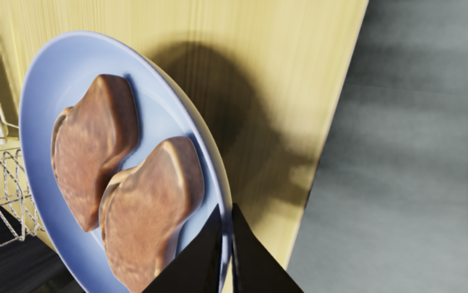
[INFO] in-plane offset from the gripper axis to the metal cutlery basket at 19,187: 22.2 cm to the left / 3.9 cm down.
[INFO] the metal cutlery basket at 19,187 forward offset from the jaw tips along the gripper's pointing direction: 7.4 cm.
